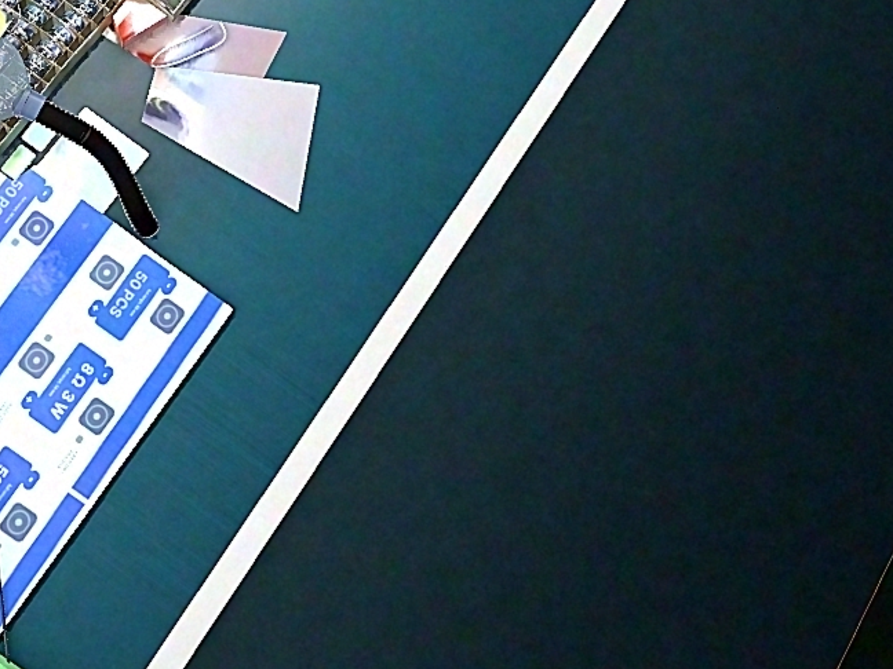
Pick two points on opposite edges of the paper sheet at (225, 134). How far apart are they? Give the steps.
True size ≈ 37.6 cm
Opposite edges: (142, 120), (308, 148)
Size in the image = sqrt((308 - 142)^2 + (148 - 120)^2) = 168 px
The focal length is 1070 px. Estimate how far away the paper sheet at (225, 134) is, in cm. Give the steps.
Depth = focal length * true size / size in the image = 1070 * 37.6 / 168 = 239.5 cm
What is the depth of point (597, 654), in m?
2.327
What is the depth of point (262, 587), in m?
2.223
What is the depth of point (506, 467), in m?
2.367
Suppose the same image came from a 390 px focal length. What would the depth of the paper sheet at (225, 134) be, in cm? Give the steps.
Depth = focal length * true size / size in the image = 390 * 37.6 / 168 = 87.3 cm
